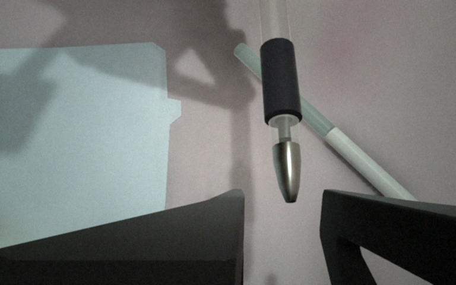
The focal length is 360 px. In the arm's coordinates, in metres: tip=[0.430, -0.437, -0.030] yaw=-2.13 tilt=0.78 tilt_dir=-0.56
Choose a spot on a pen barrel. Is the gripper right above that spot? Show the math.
Pen barrel: pixel (374, 171)
Spot straight below the gripper: (261, 254)
Offset right in the image ≈ 0.054 m
Offset up in the image ≈ 0.036 m
Image right, in the arm's axes = (cos(yaw), sin(yaw)) = (cos(-2.13), sin(-2.13)) = (-0.531, -0.848)
Image up, in the arm's axes = (-sin(yaw), cos(yaw)) = (0.848, -0.531)
Move = offset right * image right + offset up * image up = 0.054 * (-0.531, -0.848) + 0.036 * (0.848, -0.531) = (0.002, -0.065) m
Goal = tip + move = (0.430, -0.437) + (0.002, -0.065) = (0.432, -0.502) m
Length of the move = sqrt(0.002^2 + (-0.065)^2) = 0.065 m
Lined up (within 0.02 m)? 0.065 >= 0.02, so no
